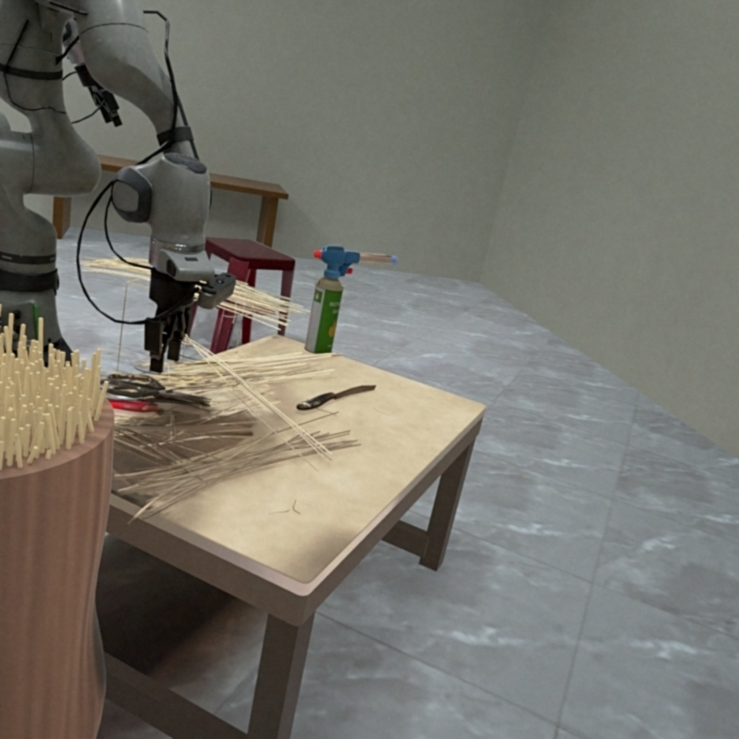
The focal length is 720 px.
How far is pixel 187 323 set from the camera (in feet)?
4.259

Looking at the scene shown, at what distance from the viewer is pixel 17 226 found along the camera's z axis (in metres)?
1.308

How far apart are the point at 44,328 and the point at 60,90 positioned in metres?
0.441

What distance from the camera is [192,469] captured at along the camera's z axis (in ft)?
3.567

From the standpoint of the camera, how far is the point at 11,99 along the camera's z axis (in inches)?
46.90

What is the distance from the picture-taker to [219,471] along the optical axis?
3.539 feet

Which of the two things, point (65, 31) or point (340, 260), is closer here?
point (340, 260)

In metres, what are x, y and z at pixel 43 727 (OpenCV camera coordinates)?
(-0.339, 0.372, 0.749)

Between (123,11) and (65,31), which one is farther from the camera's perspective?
(65,31)

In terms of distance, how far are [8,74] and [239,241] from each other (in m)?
1.467

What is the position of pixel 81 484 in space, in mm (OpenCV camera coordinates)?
(-278, 111, 694)

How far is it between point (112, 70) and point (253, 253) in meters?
1.391

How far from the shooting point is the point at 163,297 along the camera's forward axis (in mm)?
1190

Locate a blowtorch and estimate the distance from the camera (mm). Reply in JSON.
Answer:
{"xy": [325, 285], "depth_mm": 1655}

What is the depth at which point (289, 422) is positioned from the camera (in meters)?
1.288

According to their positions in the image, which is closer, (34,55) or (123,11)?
(123,11)

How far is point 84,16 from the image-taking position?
113.9 centimetres

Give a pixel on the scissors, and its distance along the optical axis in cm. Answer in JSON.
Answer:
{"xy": [152, 391], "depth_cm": 127.5}

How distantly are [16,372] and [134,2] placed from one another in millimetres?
743
